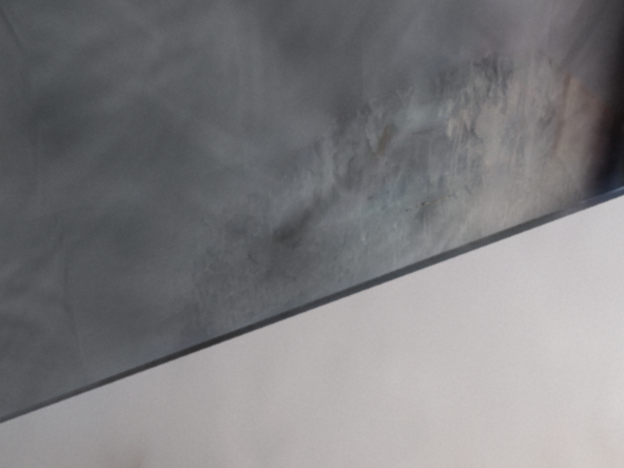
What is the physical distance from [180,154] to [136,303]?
48.3 cm

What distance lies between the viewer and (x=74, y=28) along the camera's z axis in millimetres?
1933

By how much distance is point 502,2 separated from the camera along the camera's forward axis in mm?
2650

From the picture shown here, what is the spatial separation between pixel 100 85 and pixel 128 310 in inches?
27.56

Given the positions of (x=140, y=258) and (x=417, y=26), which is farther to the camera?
(x=417, y=26)

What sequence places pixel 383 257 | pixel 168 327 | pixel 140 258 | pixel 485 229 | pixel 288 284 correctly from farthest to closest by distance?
pixel 485 229, pixel 383 257, pixel 288 284, pixel 168 327, pixel 140 258

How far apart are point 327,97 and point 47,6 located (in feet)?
2.876

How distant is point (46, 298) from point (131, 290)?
0.809 ft

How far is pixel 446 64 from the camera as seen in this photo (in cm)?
263.4

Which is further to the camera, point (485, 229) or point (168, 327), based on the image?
point (485, 229)

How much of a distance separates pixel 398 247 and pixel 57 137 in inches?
52.68

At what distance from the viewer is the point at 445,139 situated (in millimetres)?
2783

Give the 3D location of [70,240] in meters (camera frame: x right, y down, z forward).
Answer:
(-0.665, 0.019, 2.168)

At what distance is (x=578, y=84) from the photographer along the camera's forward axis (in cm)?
303.8

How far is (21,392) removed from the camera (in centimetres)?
229.4

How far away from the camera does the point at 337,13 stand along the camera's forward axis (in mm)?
2318

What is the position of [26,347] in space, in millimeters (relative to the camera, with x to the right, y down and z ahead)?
(-810, 322, 2240)

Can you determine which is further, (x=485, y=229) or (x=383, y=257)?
(x=485, y=229)

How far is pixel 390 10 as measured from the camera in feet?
7.925

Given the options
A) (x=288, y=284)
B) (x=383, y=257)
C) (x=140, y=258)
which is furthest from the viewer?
(x=383, y=257)

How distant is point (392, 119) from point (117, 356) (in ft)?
3.826

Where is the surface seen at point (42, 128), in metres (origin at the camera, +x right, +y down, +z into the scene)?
(-0.680, -0.267, 1.994)

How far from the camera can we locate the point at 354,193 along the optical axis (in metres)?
2.661
